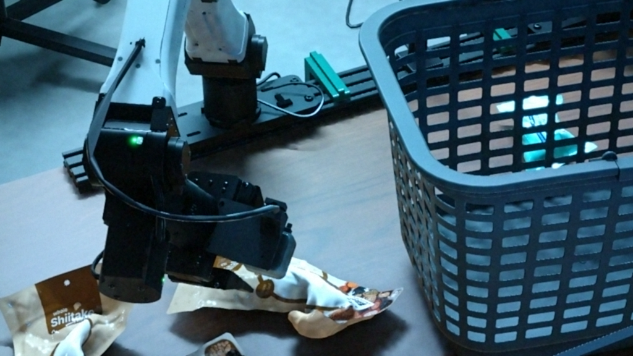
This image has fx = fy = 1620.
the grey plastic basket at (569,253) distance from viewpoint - 5 feet
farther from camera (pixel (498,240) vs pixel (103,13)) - pixel (103,13)
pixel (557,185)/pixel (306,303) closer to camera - pixel (557,185)
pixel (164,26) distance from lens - 5 feet
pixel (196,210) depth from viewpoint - 5 feet
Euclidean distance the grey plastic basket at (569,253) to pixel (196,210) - 1 foot
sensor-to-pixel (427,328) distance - 5 feet
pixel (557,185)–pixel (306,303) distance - 1 foot
